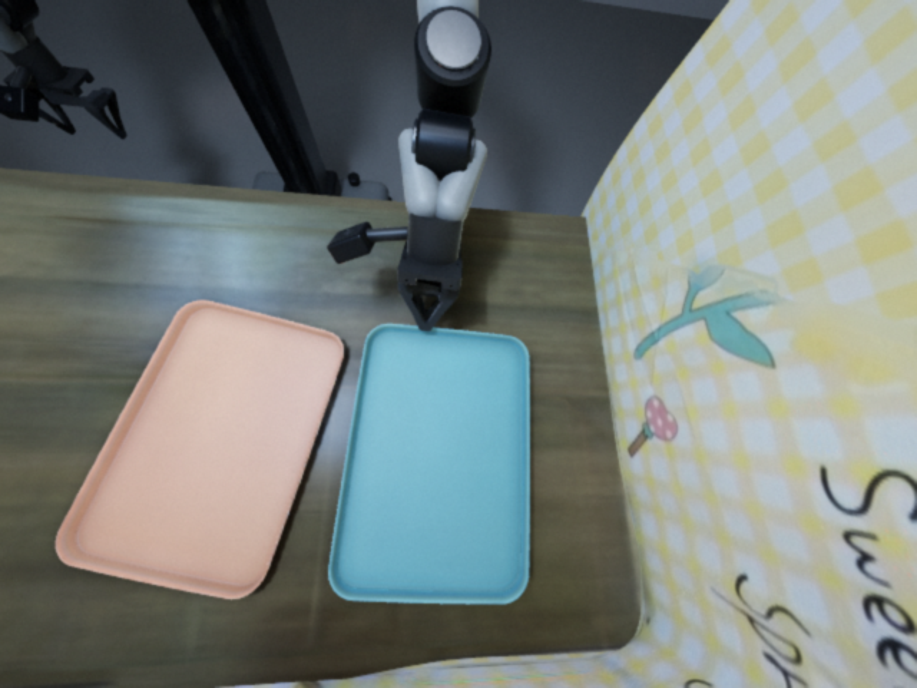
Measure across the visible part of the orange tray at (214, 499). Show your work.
Physical size ≈ 21.8 cm
Edges: (117, 419), (299, 484)
Size in the image = √((299 − 117)² + (484 − 419)²) = 193 px
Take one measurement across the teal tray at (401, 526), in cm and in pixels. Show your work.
Physical size ≈ 22.0 cm
Edges: (345, 461), (530, 469)
Size in the image = √((530 − 345)² + (469 − 461)²) = 185 px
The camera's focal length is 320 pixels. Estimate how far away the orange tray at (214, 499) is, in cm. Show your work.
Depth = focal length × physical size ÷ size in the image = 320 × 21.8 ÷ 193 = 36.1 cm
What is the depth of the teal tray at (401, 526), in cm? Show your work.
Depth = focal length × physical size ÷ size in the image = 320 × 22.0 ÷ 185 = 38.1 cm
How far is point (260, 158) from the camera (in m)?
1.348
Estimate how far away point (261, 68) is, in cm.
64.5
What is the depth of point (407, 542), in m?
0.356
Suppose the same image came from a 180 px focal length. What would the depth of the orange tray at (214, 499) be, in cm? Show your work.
Depth = focal length × physical size ÷ size in the image = 180 × 21.8 ÷ 193 = 20.3 cm
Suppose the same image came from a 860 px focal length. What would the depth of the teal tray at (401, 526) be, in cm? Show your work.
Depth = focal length × physical size ÷ size in the image = 860 × 22.0 ÷ 185 = 102.3 cm
